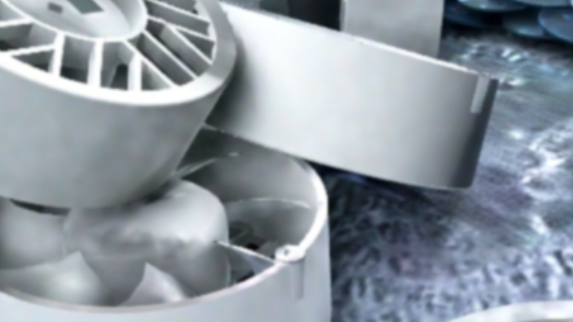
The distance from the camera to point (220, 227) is 9 in.
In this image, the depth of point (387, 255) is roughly 10 in.
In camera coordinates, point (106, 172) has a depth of 8 in.
